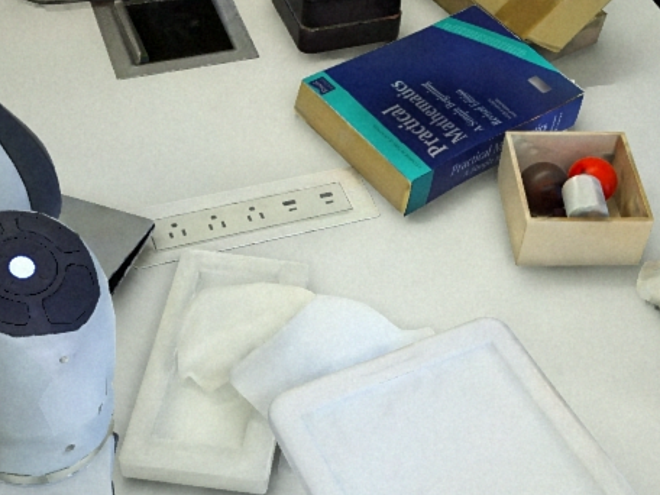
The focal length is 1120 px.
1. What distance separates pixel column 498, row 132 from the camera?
Close to 112 cm.
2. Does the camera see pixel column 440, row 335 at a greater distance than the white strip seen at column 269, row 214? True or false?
False.
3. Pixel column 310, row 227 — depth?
That's 108 cm.
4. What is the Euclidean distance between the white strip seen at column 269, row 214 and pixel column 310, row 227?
About 4 cm, straight-line.
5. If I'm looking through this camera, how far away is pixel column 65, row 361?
Around 54 cm.
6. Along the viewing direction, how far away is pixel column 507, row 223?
Depth: 109 cm.
